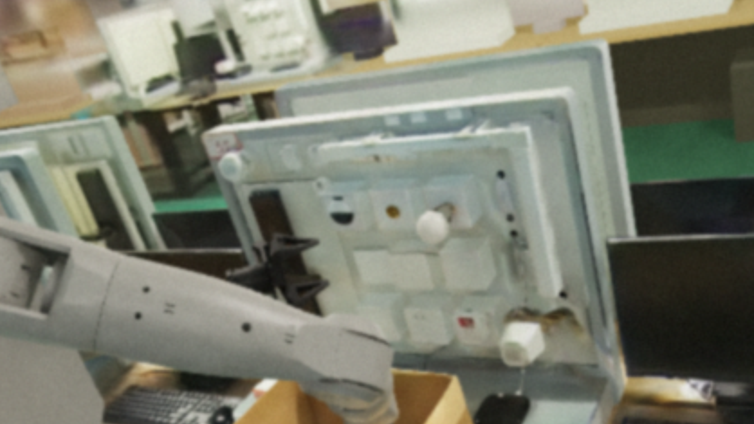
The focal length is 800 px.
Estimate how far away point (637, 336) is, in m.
1.567
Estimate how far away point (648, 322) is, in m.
1.542
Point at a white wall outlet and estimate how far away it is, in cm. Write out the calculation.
Location: (419, 316)
Edge pixels: (430, 296), (430, 344)
Span in pixels = 344 - 296 = 48 px
Actual span ~ 10.2 cm
Depth = focal length * actual span / span in pixels = 800 * 10.2 / 48 = 170.0 cm
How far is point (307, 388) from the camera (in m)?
0.982
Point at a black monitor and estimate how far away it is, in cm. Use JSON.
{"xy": [661, 294], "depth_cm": 150.4}
